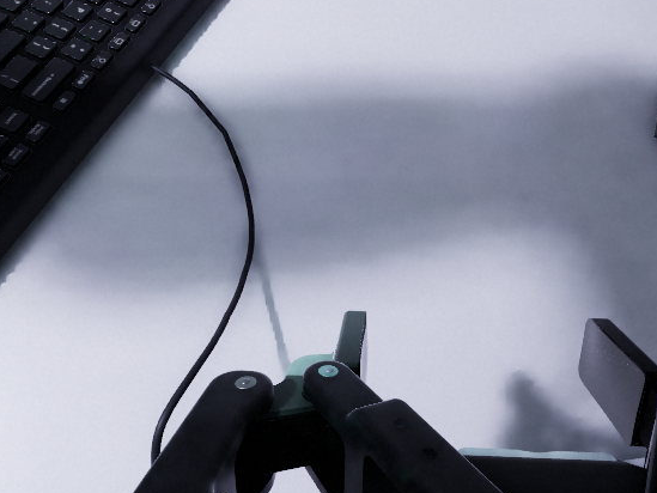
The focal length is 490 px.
- For this image, determine the depth of the spot at (618, 403). In centimetres, please. Answer in JSON.
- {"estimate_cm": 12.6}
- How far from the camera would you say the spot at (628, 433) is? In centimetres, please. Answer in JSON.
- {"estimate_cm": 12.0}
- Along the viewing direction, how far away is the spot at (213, 372)? In centimetres, please. Answer in JSON.
- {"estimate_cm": 28.9}
